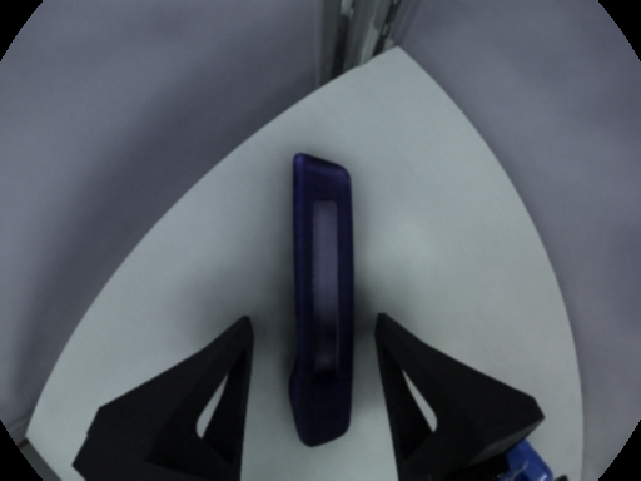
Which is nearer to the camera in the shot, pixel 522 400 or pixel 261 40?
pixel 522 400

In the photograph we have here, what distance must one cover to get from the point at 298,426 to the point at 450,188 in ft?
0.464

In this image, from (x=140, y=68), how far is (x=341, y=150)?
0.095 metres

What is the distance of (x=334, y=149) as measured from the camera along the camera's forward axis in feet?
0.370

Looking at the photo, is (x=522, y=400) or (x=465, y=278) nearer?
(x=522, y=400)

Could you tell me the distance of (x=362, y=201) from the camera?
0.113 meters

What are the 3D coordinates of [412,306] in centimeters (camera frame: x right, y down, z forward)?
(4.5, 3.2, 11.5)

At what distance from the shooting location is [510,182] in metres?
0.116

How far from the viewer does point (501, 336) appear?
117mm

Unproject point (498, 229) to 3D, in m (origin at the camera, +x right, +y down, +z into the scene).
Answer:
(0.099, -0.006, 0.116)

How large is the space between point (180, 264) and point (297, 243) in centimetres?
6.2

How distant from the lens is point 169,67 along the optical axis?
0.073 meters

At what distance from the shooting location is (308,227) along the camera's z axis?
3.93 inches

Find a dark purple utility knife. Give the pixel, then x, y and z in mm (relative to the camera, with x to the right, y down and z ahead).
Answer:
(318, 197), at (-1, -17, 100)

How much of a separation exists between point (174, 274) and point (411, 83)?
0.525 feet

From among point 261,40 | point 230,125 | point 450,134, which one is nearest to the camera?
point 261,40

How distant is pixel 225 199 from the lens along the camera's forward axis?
0.112 m

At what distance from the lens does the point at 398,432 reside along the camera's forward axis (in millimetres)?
72
